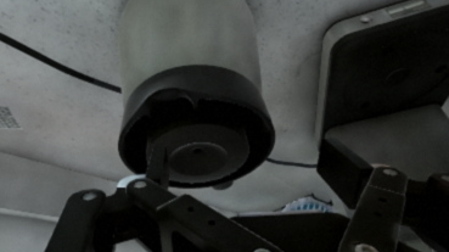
Operator: how far from the silver jug near <161, 40> are the gripper tips right now
Use cm.
Robot: About 11.8 cm.
Operator: How far in front of the tool tip does point <254, 115> sit along the gripper's axis, ignoring sideways offset (cm)?
Robot: About 7.7 cm.
Operator: which way to nudge the arm for point <302, 79>, left or right
Robot: Right.
Operator: You're trying to reach point <254, 115>. Move left or right?
Robot: Right.
Operator: Tell me whether the jaws would still fall short of point <302, 79> once pushed 60 cm along their axis. (yes/no)
Robot: No.
